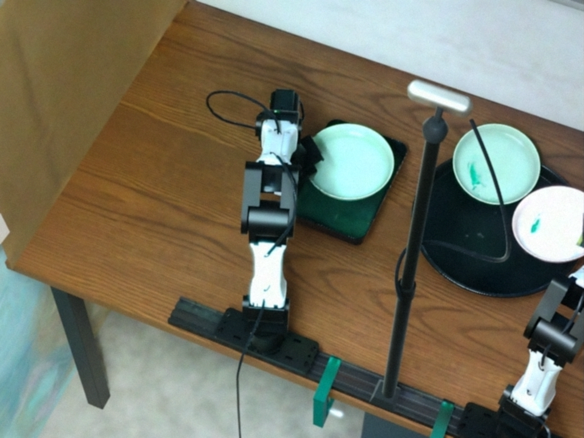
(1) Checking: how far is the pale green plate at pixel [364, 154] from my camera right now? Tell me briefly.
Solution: Roughly 2.54 m.
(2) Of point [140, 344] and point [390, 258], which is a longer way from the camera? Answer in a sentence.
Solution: Point [140, 344] is the farther one.
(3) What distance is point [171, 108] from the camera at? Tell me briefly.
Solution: Roughly 2.73 m from the viewpoint.
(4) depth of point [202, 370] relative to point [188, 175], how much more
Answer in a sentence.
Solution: The gap is 0.57 m.
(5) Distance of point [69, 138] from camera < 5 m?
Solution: yep
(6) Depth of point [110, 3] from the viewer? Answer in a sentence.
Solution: It's roughly 2.51 m from the lens.
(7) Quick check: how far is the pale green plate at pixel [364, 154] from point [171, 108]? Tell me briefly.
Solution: Close to 0.47 m.
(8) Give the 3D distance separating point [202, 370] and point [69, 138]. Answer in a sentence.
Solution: That's roughly 0.89 m.
